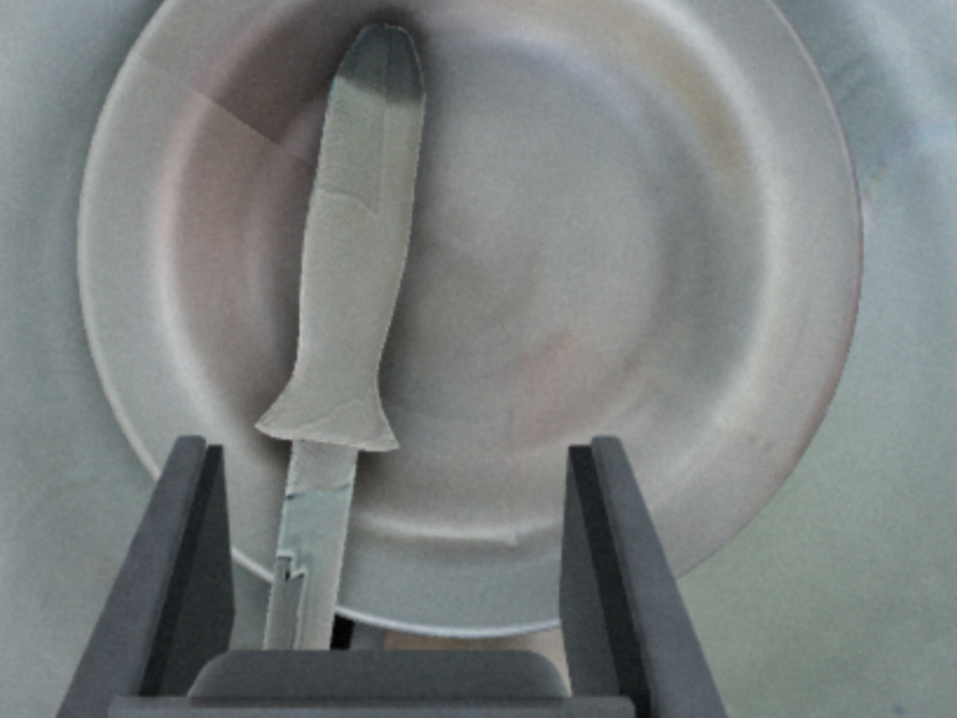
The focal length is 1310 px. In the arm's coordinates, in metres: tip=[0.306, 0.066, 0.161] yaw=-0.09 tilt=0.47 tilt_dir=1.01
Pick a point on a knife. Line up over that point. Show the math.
Knife: at (361, 146)
Spot straight below the gripper: (254, 411)
Offset right in the picture ≈ 0.029 m
Offset up in the picture ≈ 0.075 m
Picture right, in the arm's axes = (cos(yaw), sin(yaw)) = (cos(-0.09), sin(-0.09)) = (0.996, -0.090)
Picture up, in the arm's axes = (-sin(yaw), cos(yaw)) = (0.090, 0.996)
Move = offset right · picture right + offset up · picture up = 0.029 · (0.996, -0.090) + 0.075 · (0.090, 0.996) = (0.036, 0.072) m
New position = tip + move = (0.306, 0.066) + (0.036, 0.072) = (0.342, 0.138) m
Distance to move = √(0.036² + 0.072²) = 0.080 m
Lined up to begin with (within 0.02 m)? 0.080 ≥ 0.02, so no
